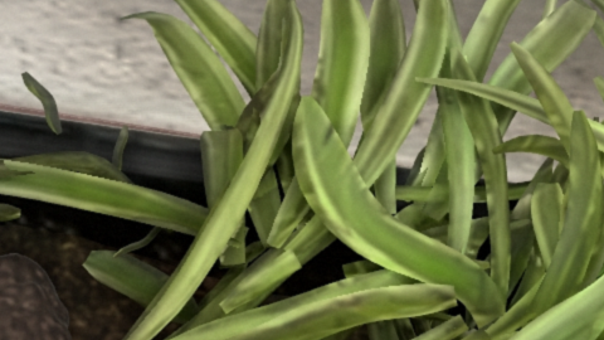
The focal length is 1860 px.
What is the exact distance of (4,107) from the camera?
76.4cm

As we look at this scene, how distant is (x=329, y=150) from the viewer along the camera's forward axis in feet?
1.814

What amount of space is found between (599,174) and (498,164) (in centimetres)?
5.5

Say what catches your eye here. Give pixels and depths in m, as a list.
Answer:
- spider plant (268, 339): 0.522 m

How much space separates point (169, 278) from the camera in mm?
535

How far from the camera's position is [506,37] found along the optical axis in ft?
2.353

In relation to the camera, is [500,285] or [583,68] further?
[583,68]

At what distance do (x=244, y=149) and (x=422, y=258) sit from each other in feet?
0.214

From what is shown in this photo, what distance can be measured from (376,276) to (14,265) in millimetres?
115

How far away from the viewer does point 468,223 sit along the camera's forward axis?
553mm

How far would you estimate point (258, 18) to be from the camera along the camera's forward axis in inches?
28.70

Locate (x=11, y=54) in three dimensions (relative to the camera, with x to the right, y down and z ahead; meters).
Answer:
(-0.118, -0.047, 0.765)

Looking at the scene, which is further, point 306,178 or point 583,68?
point 583,68

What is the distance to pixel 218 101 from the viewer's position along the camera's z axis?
58.9 centimetres

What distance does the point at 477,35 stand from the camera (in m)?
0.578

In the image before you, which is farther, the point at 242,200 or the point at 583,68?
the point at 583,68

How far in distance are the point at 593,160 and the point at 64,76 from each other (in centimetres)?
31.9

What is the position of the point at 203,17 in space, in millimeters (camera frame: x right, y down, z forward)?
(-33, -51, 621)
